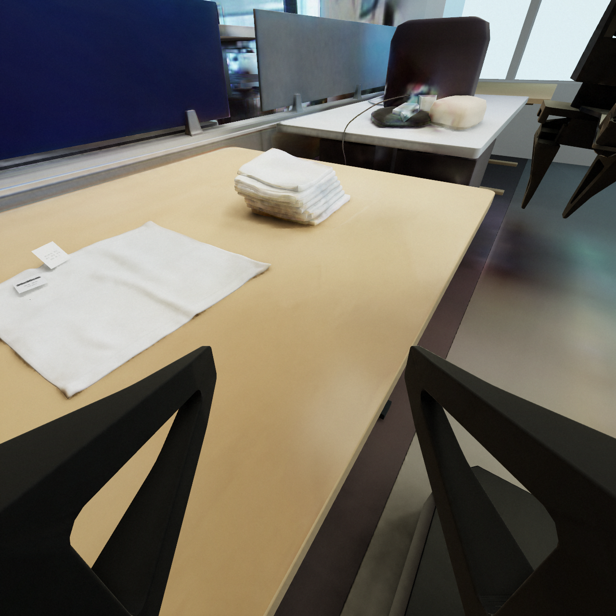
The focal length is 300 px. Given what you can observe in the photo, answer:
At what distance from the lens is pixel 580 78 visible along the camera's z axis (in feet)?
0.87

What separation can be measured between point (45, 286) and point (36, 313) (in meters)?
0.07

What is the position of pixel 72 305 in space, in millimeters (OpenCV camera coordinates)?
(-317, -3, 407)

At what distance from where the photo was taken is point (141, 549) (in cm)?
7.0

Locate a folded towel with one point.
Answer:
(283, 176)

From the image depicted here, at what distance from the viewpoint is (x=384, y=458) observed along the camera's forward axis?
3.186ft

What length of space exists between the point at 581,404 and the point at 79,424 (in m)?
1.53

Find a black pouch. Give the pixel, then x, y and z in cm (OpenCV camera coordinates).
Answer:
[417, 120], at (40.8, -69.8, 112.3)

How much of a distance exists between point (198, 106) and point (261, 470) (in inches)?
44.34

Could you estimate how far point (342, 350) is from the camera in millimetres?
345

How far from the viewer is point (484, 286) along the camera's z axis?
1677mm

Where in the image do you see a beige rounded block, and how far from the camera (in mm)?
[448,112], 1083 mm

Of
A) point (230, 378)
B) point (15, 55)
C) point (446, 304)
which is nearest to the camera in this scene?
point (230, 378)

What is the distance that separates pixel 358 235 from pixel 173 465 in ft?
1.74

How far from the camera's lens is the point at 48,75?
66.8cm

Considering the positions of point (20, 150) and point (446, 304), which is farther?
point (446, 304)

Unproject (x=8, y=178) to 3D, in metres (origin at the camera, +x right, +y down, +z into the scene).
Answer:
(-0.654, -0.283, 0.658)

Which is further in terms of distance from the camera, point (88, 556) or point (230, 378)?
point (230, 378)

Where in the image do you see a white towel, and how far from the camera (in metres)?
[76, 307], 0.405 metres

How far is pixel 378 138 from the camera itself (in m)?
1.02

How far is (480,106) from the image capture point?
3.573 ft
